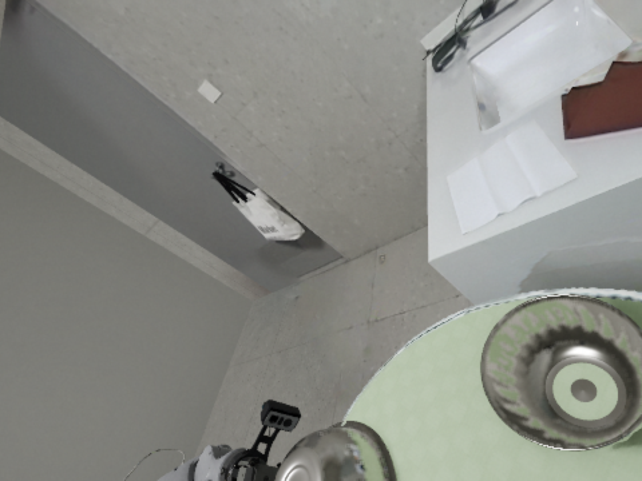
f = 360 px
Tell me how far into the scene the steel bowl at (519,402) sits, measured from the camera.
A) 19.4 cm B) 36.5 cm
B
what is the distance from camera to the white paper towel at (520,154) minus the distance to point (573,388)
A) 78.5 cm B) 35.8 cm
B
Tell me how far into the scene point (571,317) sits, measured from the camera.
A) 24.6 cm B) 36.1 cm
B
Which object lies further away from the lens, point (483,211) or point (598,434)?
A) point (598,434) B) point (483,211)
B
